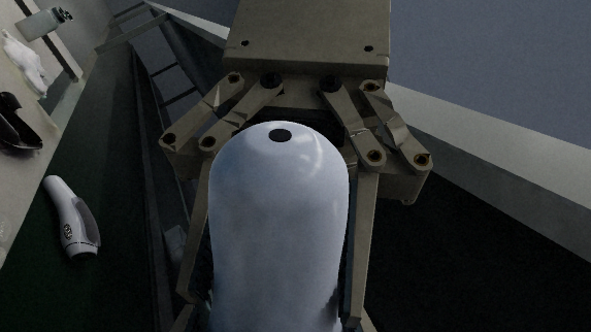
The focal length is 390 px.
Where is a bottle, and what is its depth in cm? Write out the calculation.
Location: (50, 21)
Edges: (20, 33), (66, 11)
Span in pixels = √((66 − 20)² + (33 − 11)²) = 51 px
Actual span ≈ 14.7 cm
Distance from the camera = focal length × actual span ÷ span in pixels = 390 × 14.7 ÷ 51 = 112.4 cm
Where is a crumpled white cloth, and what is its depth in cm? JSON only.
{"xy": [30, 66], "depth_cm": 96.4}
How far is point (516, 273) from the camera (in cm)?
33.9
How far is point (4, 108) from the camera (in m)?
0.70
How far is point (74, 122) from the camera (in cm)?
119.8
